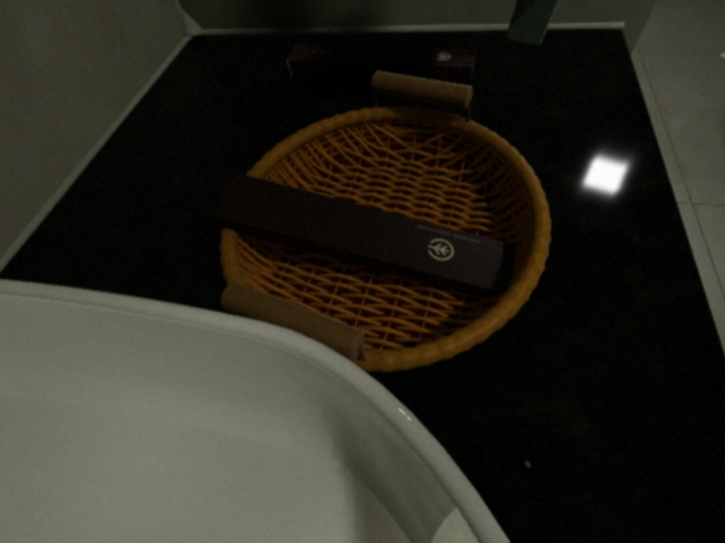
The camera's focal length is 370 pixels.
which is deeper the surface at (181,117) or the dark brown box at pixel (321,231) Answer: the surface at (181,117)
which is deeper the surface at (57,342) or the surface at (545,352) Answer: the surface at (545,352)
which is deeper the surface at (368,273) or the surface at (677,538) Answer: the surface at (368,273)
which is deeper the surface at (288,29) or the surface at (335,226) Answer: the surface at (288,29)
